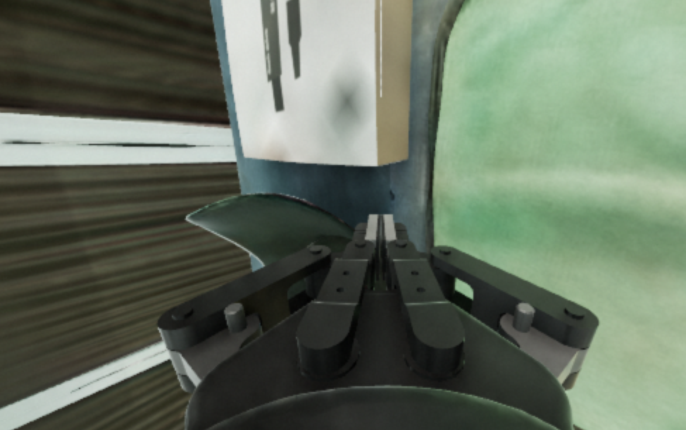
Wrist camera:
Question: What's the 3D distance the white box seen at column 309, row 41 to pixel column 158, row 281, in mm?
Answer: 580

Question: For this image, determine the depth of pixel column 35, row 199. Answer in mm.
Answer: 443

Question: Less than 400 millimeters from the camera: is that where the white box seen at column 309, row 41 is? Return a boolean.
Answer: True

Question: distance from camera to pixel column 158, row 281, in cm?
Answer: 61.2

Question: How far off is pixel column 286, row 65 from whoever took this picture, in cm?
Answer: 24.8

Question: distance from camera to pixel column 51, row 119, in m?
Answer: 0.402

